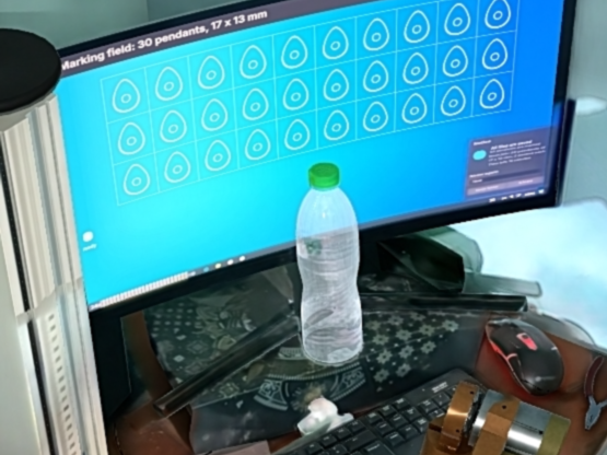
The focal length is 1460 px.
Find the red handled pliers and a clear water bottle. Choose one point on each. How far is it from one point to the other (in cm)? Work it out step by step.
Red handled pliers: at (595, 411), depth: about 163.6 cm
Clear water bottle: at (337, 331), depth: about 156.2 cm
Difference in the image plane: about 30.3 cm
Depth difference = 163.6 - 156.2 = 7.4 cm
Straight-line distance = sqrt(difference in the image plane^2 + depth difference^2) = sqrt(30.3^2 + 7.4^2) = 31.2 cm
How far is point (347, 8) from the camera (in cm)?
140.5
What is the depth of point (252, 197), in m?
1.505
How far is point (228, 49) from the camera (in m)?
1.381
